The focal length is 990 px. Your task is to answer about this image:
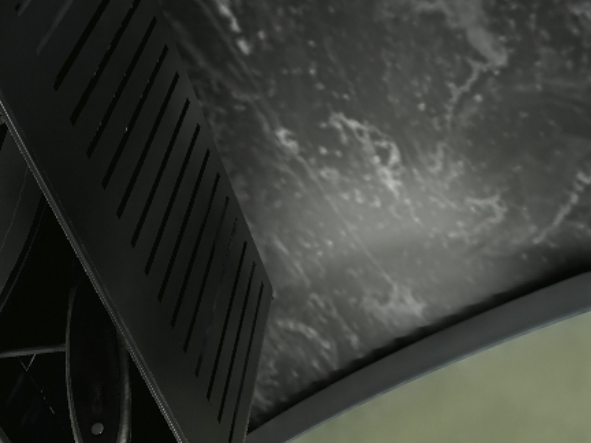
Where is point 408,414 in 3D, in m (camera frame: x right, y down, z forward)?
(0.043, 0.074, 0.378)

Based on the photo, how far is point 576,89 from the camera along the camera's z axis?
1.079ft

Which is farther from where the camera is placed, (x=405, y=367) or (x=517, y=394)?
(x=405, y=367)

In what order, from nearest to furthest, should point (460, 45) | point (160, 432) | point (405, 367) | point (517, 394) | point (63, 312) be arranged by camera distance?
1. point (63, 312)
2. point (460, 45)
3. point (517, 394)
4. point (160, 432)
5. point (405, 367)

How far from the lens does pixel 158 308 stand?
29.4 centimetres

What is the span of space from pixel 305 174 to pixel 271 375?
4.49 inches

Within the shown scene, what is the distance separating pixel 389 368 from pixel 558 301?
0.08 metres

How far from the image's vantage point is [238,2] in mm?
328

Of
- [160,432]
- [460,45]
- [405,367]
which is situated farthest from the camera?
[405,367]

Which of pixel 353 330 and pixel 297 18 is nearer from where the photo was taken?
pixel 297 18

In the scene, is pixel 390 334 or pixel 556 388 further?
pixel 390 334

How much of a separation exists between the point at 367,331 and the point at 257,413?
0.255 feet

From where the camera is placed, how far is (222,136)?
1.191 feet

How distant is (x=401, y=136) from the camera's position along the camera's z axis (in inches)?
13.82

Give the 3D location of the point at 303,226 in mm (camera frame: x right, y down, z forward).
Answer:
(3, 2, 384)

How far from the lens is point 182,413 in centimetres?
29.9

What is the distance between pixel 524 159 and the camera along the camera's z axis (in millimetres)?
349

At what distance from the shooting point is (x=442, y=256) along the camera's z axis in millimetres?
383

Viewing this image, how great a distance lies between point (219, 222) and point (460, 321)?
106 millimetres

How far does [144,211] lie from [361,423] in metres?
0.15

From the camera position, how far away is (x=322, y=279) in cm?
40.1

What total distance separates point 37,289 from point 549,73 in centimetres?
17.8

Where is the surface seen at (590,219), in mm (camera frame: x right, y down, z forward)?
(108, -1, 362)
